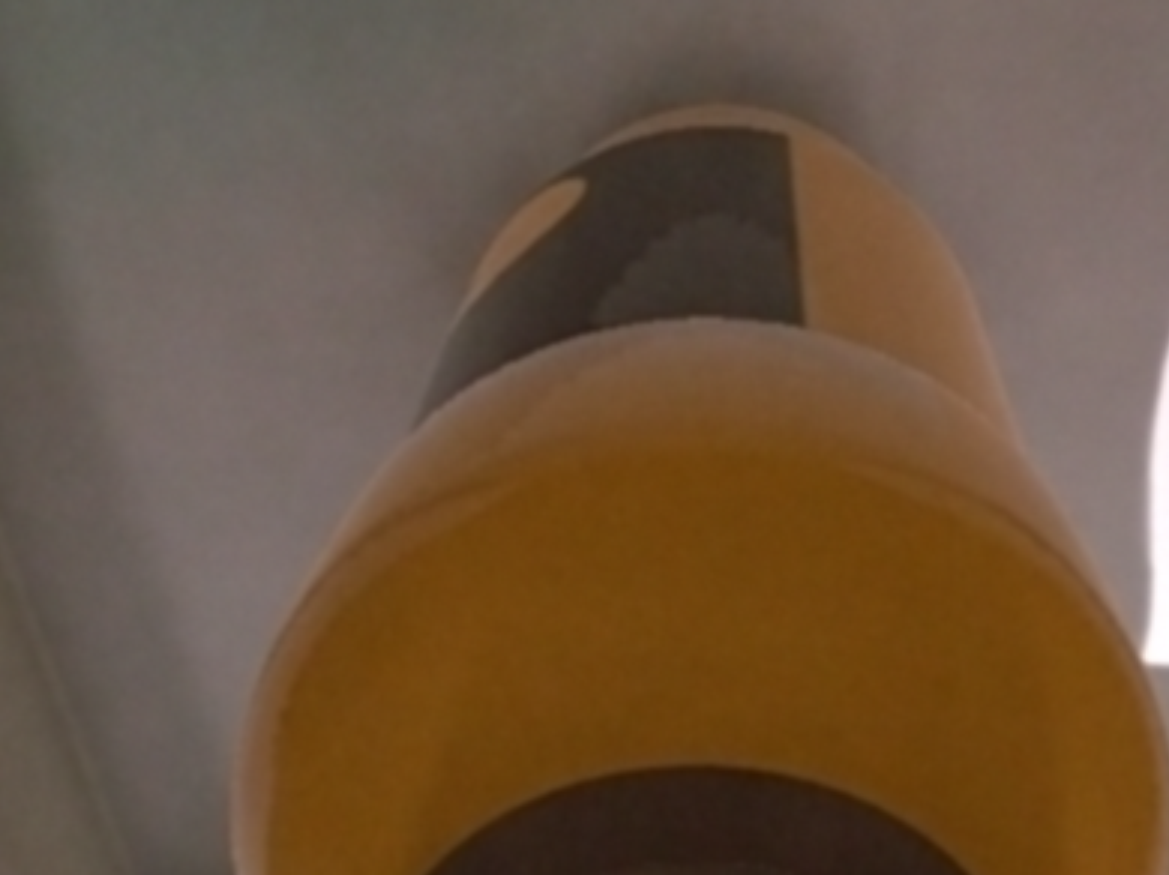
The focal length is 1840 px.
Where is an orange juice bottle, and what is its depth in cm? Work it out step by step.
Location: (720, 400)
Endpoints: (285, 618), (1132, 638)
Size in pixels = √((1132 - 285)² + (638 - 618)²) = 847 px
Actual size ≈ 4.9 cm
Distance = focal length × actual size / size in pixels = 1840 × 4.9 / 847 = 10.6 cm
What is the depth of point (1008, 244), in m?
0.21
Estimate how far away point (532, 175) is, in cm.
21.0
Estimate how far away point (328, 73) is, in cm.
20.5
